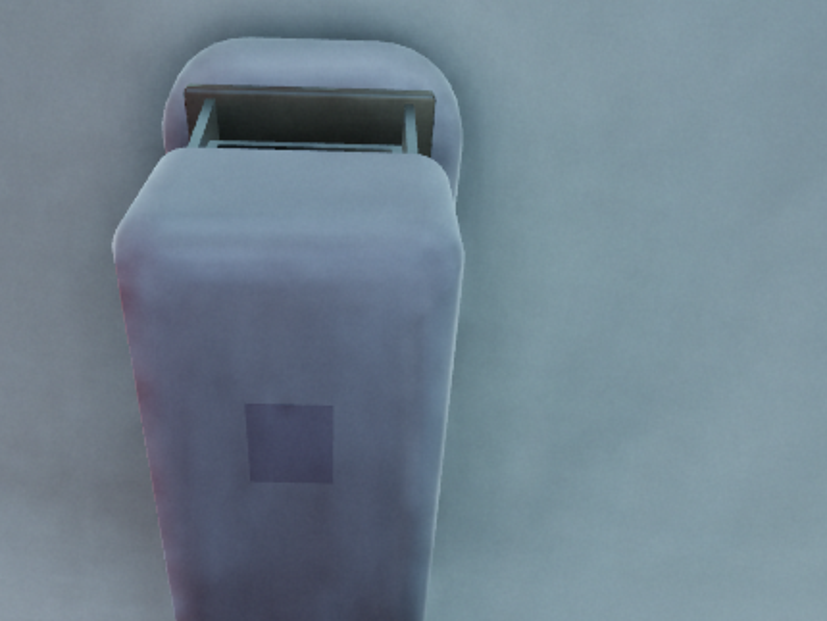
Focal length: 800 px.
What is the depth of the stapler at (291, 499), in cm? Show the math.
Physical size ≈ 2.1 cm
Edge pixels: (154, 496), (438, 503)
Size in pixels = √((438 - 154)² + (503 - 496)²) = 284 px
Depth = focal length × physical size / size in pixels = 800 × 2.1 / 284 = 5.9 cm
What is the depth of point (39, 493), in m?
0.115
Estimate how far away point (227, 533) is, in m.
0.061
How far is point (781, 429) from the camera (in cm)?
10.6
